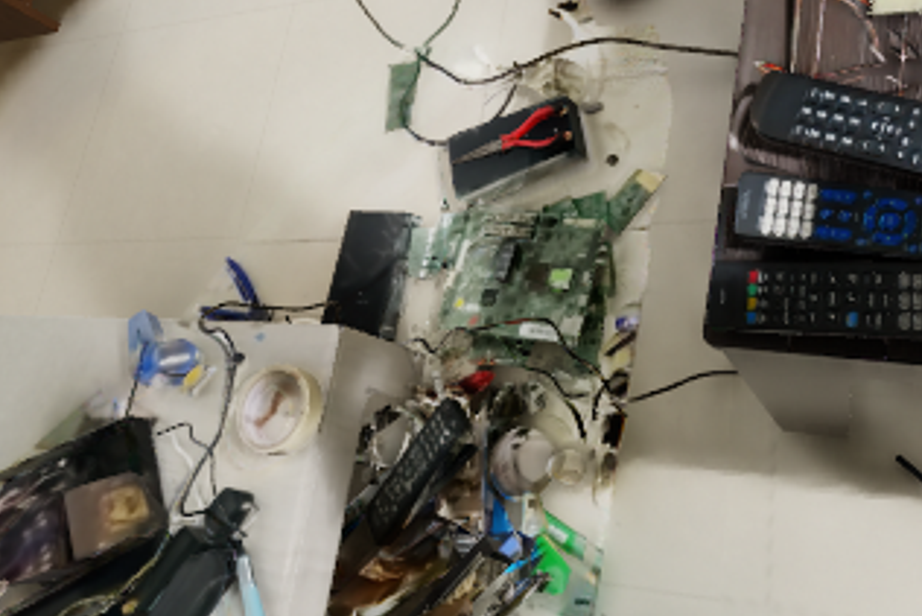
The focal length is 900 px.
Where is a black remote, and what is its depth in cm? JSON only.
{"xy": [407, 477], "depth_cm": 96.1}
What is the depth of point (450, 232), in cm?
111.6
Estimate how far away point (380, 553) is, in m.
1.01
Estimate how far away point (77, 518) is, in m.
0.91
